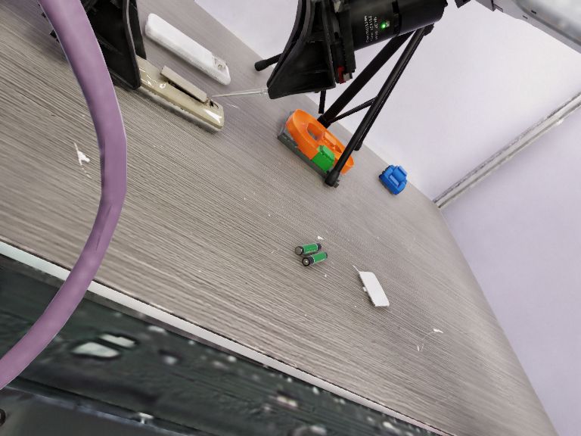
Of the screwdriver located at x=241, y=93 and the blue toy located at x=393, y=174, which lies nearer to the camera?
the screwdriver
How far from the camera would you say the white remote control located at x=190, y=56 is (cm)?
52.1 centimetres
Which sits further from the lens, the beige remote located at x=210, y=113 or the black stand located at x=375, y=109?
the black stand
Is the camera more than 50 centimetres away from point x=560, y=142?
yes
